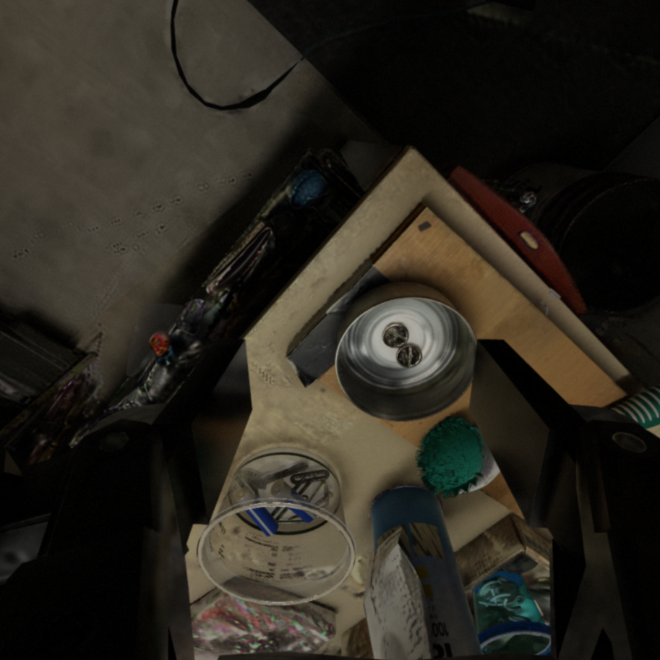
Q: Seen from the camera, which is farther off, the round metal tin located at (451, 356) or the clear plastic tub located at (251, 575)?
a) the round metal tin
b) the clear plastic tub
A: b
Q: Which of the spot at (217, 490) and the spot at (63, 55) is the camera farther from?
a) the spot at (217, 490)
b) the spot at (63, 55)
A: b
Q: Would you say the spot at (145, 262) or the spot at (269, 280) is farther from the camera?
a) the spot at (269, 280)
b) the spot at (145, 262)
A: b
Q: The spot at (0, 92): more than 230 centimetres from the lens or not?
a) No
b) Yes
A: a
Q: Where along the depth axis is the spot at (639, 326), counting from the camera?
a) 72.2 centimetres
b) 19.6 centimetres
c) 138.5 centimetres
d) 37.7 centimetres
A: a
